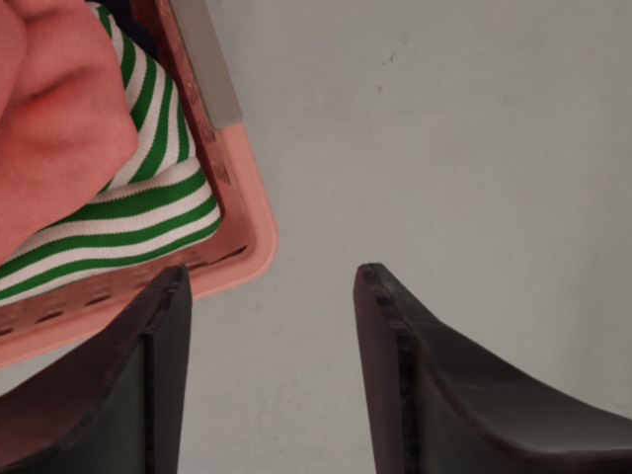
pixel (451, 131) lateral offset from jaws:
Right by 9.0cm
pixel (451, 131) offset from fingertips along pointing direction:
16.1cm
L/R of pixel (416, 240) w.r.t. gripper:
Right
